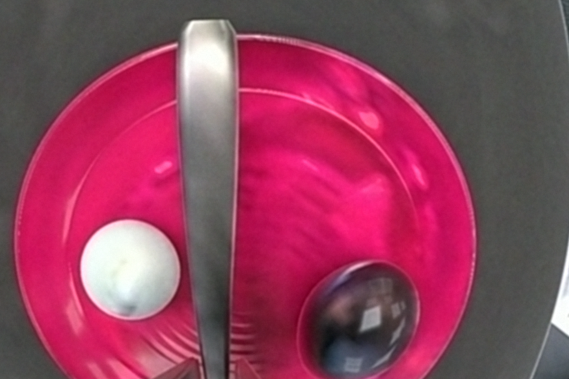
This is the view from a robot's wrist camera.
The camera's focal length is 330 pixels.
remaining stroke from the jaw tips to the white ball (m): 0.018
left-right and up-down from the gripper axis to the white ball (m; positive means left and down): (+0.021, -0.026)
